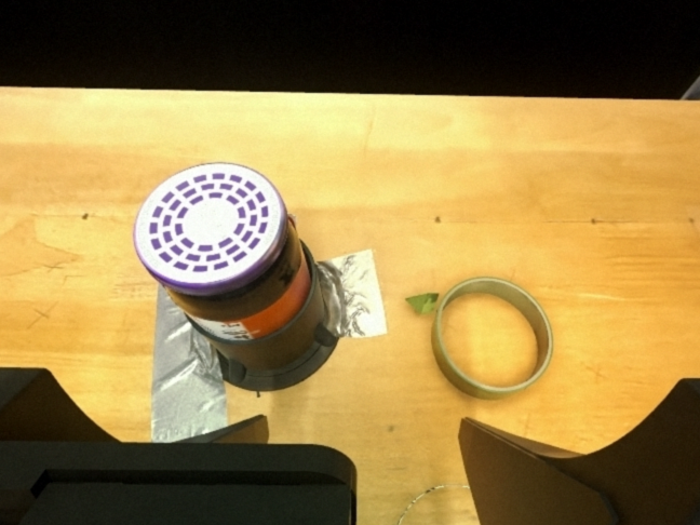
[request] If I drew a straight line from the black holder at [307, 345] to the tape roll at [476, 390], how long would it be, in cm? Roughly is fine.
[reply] about 12 cm
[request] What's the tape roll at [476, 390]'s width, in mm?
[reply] about 84 mm
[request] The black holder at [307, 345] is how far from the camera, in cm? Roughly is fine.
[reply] about 28 cm
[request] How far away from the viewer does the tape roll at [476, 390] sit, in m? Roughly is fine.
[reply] about 0.27 m
